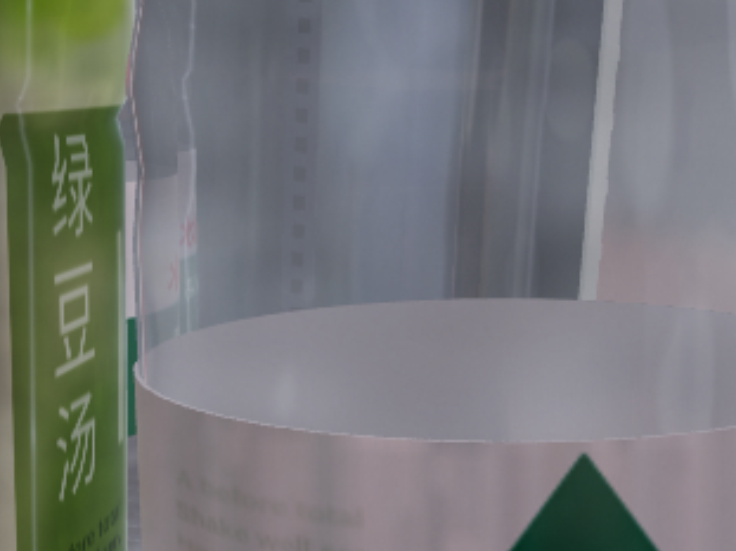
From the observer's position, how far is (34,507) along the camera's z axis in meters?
0.24

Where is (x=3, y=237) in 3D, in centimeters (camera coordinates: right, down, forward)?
(-7.1, -0.7, 22.0)

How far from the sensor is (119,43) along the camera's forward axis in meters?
0.25

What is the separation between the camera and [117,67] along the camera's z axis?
251 millimetres

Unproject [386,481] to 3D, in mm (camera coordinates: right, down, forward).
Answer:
(1, 13, 65)

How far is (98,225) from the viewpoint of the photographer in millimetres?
254

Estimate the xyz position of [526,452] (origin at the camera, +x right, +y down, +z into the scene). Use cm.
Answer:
(1.0, 1.1, 6.3)

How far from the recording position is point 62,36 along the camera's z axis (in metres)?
0.23

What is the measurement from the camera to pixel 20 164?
22.1cm

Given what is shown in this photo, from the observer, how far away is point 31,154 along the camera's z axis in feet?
0.74

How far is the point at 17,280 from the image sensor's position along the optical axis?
224 millimetres

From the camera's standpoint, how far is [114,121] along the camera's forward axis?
262 mm
